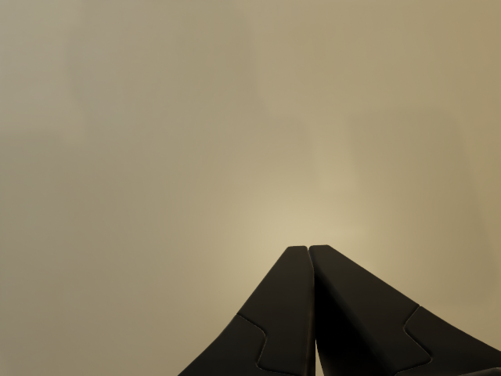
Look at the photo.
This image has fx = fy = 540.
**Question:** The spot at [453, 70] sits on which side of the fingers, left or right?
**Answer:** Going by the photo, right.

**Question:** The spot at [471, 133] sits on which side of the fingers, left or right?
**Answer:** Going by the photo, right.

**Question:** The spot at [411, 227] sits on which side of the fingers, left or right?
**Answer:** Going by the photo, right.

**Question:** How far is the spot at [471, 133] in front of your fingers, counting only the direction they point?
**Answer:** 12.2 cm forward.

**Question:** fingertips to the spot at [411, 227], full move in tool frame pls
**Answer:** Move 5.2 cm right, 3.6 cm down and 9.6 cm forward.

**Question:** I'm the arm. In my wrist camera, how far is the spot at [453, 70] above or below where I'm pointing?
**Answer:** That's 1.8 cm up, gripper frame.

